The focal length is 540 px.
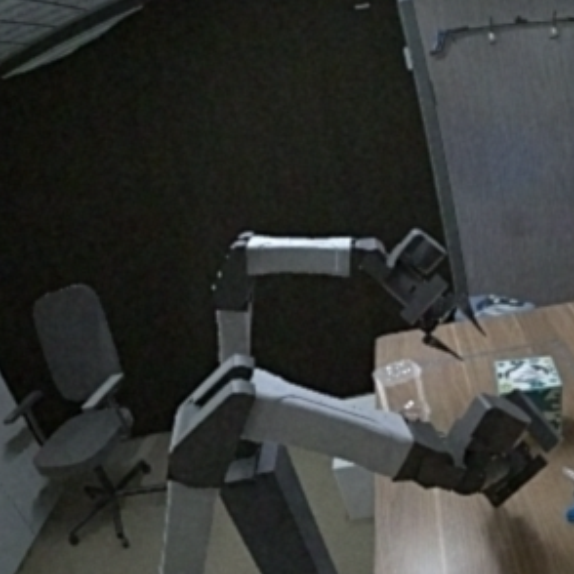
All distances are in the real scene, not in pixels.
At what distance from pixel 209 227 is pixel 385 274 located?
187.7 centimetres

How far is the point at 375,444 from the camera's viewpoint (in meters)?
0.542

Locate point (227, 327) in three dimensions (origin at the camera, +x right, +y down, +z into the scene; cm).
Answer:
(-11.1, 7.2, 99.9)

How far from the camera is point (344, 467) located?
1893 millimetres

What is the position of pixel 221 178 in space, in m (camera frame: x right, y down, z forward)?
(-0.326, -0.533, 2.604)

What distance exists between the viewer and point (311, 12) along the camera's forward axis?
2269 mm

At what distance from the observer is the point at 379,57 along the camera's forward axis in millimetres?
2297

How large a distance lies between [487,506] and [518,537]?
8.9 cm

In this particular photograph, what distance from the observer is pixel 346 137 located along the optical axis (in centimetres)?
244.6

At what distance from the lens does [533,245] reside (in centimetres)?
250.0

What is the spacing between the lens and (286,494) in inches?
42.43

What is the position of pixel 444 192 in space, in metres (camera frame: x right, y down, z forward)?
(0.733, -0.472, 2.488)

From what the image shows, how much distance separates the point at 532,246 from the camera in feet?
8.219

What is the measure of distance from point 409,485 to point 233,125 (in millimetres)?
2028

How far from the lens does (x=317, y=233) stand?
2.624 m

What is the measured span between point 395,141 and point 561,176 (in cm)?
83.0
